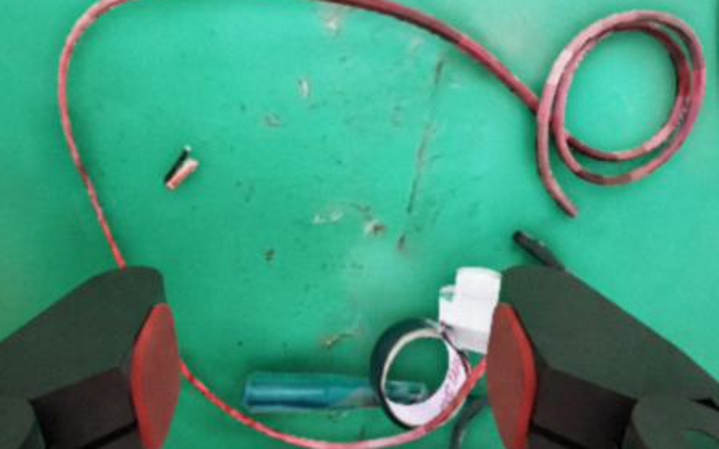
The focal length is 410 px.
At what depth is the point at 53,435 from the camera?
0.296 feet

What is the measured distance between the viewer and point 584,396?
0.097m

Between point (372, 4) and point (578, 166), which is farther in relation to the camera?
point (578, 166)

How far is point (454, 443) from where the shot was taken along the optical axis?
251 mm

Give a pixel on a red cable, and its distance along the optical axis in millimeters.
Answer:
(478, 53), 164 millimeters

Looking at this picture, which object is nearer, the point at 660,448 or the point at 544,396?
the point at 660,448

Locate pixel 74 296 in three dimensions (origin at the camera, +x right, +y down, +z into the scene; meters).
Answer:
(-0.083, 0.020, 0.117)

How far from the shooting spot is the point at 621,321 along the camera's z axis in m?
0.115

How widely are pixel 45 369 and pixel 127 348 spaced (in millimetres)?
17

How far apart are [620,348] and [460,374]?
0.129 m

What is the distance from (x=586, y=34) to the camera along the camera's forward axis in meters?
0.168

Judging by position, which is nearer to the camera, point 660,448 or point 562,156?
point 660,448

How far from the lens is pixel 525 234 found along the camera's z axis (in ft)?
0.701

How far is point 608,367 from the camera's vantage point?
0.100 meters

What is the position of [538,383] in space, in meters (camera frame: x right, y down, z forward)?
(0.041, 0.036, 0.104)

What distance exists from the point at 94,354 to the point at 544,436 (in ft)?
0.357

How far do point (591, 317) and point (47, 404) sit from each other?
13.1 cm

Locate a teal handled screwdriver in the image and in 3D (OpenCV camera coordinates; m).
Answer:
[308,391], at (-0.027, 0.083, 0.215)

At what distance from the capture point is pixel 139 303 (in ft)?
0.377
